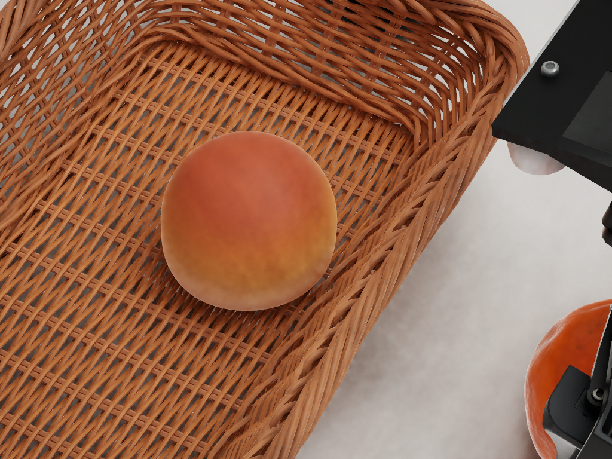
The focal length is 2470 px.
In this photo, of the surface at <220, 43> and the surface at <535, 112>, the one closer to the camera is the surface at <535, 112>.
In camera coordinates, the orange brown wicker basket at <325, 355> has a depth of 86.7 cm.
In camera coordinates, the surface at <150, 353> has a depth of 93.2 cm.
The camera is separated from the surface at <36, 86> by 98.1 cm.
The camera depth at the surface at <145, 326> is 94.0 cm.
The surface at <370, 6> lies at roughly 99.8 cm from the camera.
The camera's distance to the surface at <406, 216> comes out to 90.9 cm.
